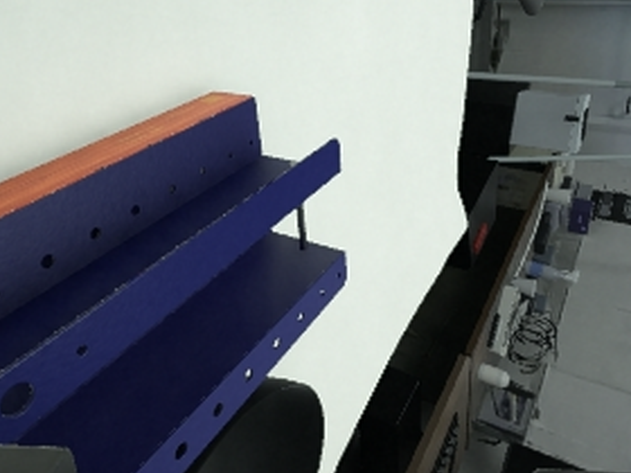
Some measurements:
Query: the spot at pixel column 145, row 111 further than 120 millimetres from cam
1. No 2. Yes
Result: 2
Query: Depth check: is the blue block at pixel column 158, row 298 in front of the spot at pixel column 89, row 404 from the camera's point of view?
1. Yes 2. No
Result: 1
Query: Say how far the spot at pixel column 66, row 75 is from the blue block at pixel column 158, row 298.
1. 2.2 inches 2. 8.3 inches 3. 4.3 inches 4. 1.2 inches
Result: 3
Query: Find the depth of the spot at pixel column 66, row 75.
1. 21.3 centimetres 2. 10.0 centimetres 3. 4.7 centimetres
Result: 1
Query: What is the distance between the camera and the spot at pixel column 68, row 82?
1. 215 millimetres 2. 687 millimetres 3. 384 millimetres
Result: 1
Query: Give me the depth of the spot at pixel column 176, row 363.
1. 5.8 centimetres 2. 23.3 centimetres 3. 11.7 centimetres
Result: 2
